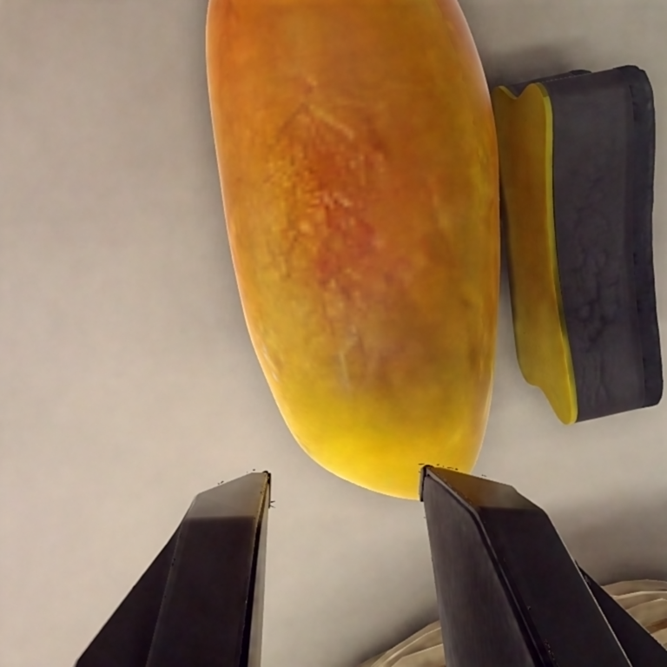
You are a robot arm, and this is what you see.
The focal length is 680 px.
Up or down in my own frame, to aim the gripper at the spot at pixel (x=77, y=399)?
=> It's down in the gripper's frame.
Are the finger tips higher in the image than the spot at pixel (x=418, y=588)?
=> Yes.
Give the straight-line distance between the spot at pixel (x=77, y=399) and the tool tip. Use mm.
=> approx 91 millimetres
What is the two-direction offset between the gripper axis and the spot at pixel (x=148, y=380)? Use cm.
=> Shift 4.2 centimetres to the left and 1.4 centimetres down.
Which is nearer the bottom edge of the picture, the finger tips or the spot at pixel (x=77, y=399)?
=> The finger tips are closer to the bottom edge than the spot at pixel (x=77, y=399).
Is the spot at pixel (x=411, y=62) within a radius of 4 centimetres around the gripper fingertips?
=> No.
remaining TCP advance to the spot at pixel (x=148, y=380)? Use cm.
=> Approx. 6.7 centimetres.
